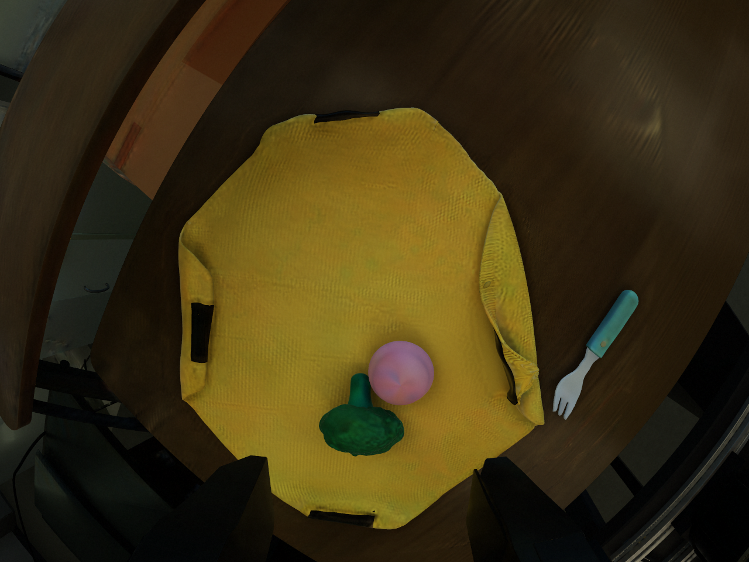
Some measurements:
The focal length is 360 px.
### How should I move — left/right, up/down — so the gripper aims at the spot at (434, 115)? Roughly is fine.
2 in right, then 6 in up

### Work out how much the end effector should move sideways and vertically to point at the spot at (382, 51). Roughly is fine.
0 in right, then 8 in up

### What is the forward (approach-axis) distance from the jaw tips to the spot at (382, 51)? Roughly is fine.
7 in

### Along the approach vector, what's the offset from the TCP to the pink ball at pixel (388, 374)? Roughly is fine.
5 in

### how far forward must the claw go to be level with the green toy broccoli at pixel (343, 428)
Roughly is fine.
4 in

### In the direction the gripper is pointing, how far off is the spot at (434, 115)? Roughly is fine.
7 in

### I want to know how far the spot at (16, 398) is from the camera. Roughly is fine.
6 in

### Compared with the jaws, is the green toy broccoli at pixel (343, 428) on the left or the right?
Left

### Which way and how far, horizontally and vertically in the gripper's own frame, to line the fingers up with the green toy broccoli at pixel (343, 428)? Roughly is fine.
1 in left, then 2 in down

